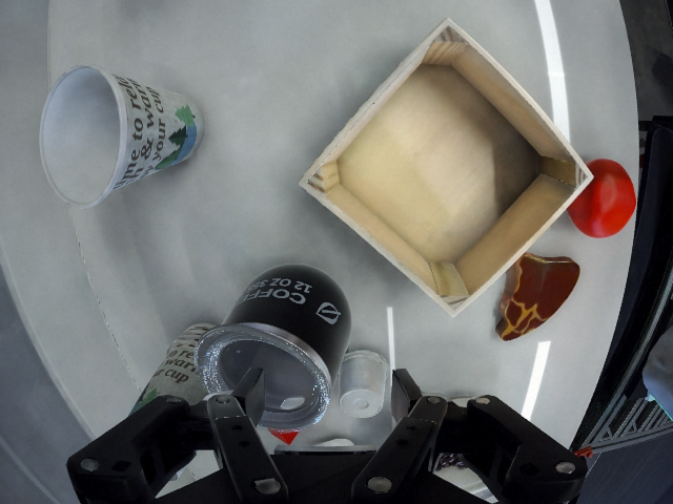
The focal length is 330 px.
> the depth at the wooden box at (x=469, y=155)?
I'd say 0.223m.
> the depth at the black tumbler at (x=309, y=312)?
I'd say 0.194m.
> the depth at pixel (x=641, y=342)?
I'd say 0.311m.
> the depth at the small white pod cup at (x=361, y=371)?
I'd say 0.271m.
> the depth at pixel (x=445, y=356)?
I'd say 0.289m.
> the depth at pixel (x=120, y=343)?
I'd say 0.354m.
